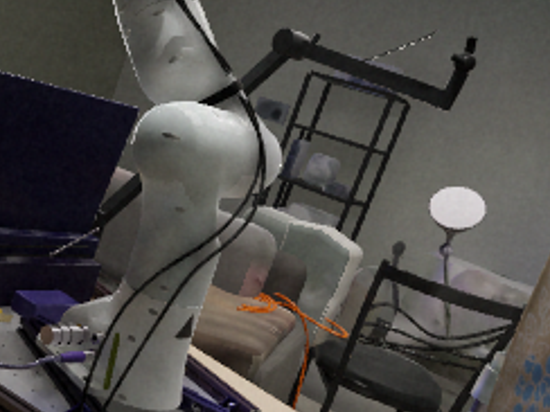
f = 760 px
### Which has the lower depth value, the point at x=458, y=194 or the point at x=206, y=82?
point at x=206, y=82

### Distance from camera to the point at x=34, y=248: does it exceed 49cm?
Yes

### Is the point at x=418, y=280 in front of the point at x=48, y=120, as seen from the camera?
No

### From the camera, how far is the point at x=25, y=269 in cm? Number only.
118.6

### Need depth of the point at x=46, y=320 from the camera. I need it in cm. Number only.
112.8

